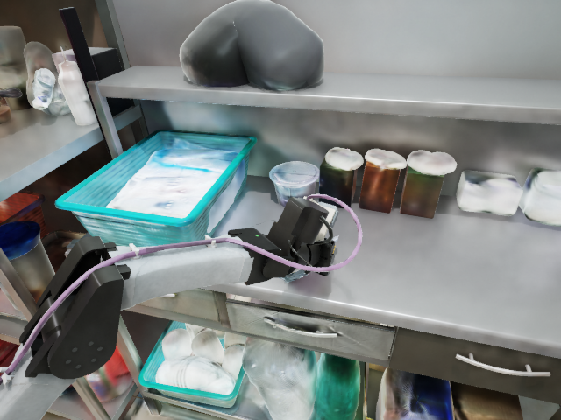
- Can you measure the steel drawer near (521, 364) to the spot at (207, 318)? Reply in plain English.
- Around 67.6 cm.
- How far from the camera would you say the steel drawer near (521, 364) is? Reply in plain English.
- I'd estimate 67.0 cm.
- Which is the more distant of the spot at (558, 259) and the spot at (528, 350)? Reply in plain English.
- The spot at (558, 259) lies farther out.
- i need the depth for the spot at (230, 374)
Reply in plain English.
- The depth is 119.0 cm.
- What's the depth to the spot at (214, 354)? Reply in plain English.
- About 120.3 cm from the camera.
